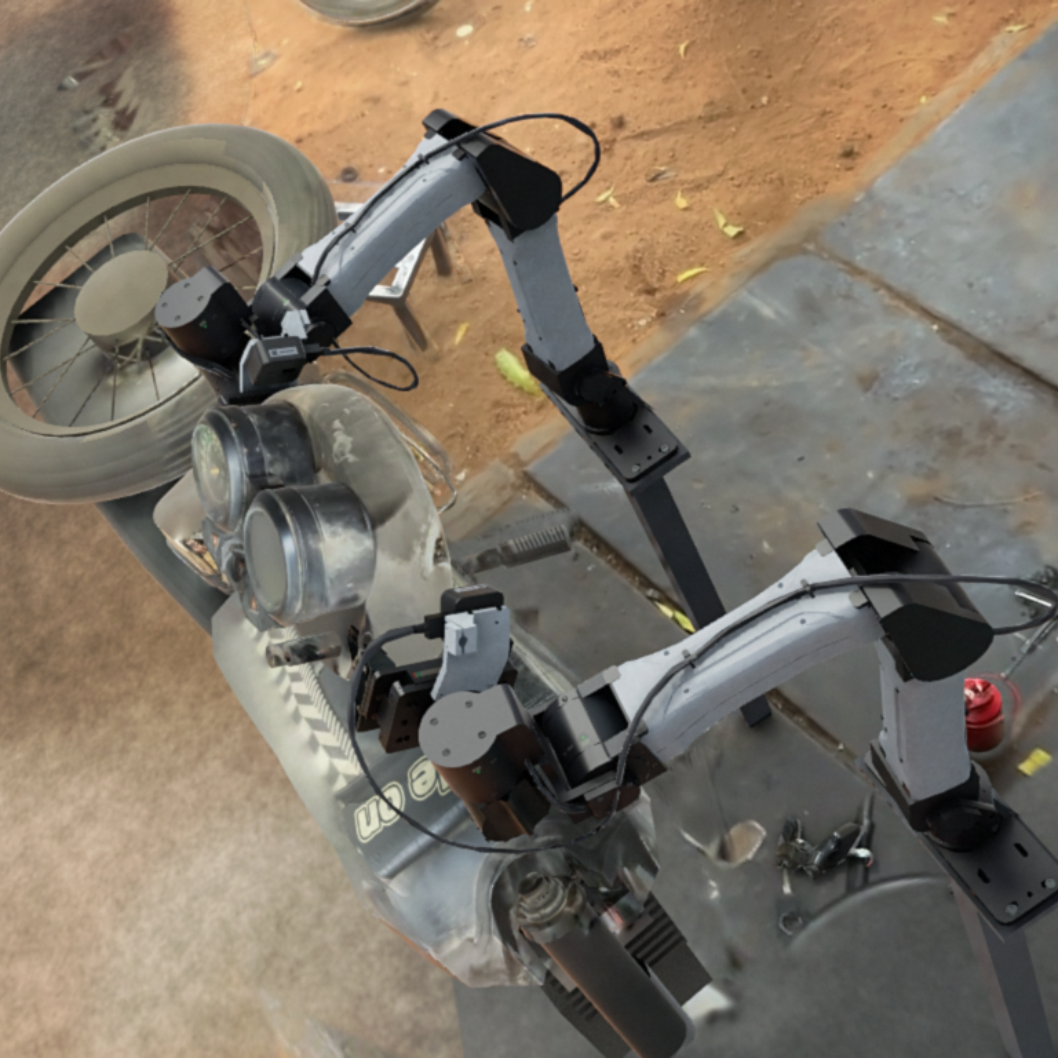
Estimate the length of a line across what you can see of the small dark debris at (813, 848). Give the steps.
Actual size ~ 13.0 cm
Endpoints: (778, 845), (873, 855)
Size in the image = sqrt((873 - 778)**2 + (855 - 845)**2) = 96 px
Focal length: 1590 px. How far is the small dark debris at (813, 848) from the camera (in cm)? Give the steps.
Depth = focal length * actual size / size in the image = 1590 * 13.0 / 96 = 215.3 cm
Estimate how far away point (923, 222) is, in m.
2.786
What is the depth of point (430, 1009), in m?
2.348
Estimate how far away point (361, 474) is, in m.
1.203
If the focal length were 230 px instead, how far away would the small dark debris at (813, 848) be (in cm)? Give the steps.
Depth = focal length * actual size / size in the image = 230 * 13.0 / 96 = 31.1 cm
